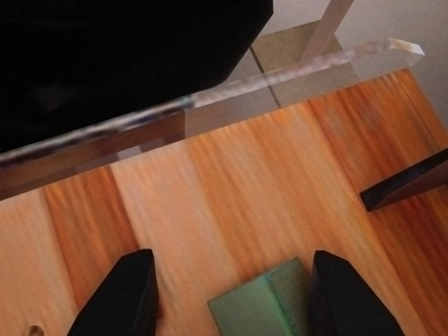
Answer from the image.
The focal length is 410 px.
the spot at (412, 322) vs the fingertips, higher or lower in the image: lower
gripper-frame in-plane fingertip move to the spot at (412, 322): 71 mm to the right, then 30 mm down
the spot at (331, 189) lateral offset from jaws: 43 mm to the right
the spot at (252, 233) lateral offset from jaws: 8 mm to the right
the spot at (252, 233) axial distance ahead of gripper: 25 mm
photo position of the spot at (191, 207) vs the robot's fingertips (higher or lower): higher
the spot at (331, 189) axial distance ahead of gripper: 42 mm
